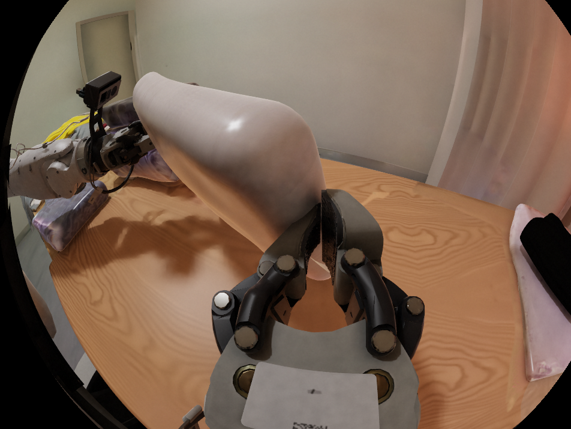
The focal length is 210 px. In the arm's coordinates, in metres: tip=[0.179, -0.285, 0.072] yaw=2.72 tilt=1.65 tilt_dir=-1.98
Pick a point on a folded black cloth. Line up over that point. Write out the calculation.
Folded black cloth: pixel (537, 235)
Spot straight below the gripper: (316, 261)
Gap right in the picture ≈ 0.409 m
Gap up in the picture ≈ 0.053 m
Picture right, in the arm's axes = (cos(yaw), sin(yaw)) = (cos(2.72), sin(2.72)) = (-0.912, 0.409)
Picture up, in the arm's axes = (-sin(yaw), cos(yaw)) = (-0.409, -0.912)
Move = gap right × picture right + gap up × picture up = 0.409 × (-0.912, 0.409) + 0.053 × (-0.409, -0.912) = (-0.395, 0.119) m
Goal = tip + move = (0.179, -0.285) + (-0.395, 0.119) = (-0.216, -0.166) m
Length of the move = √((-0.395)² + 0.119²) = 0.413 m
Already lined up (within 0.02 m)? 0.413 ≥ 0.02, so no
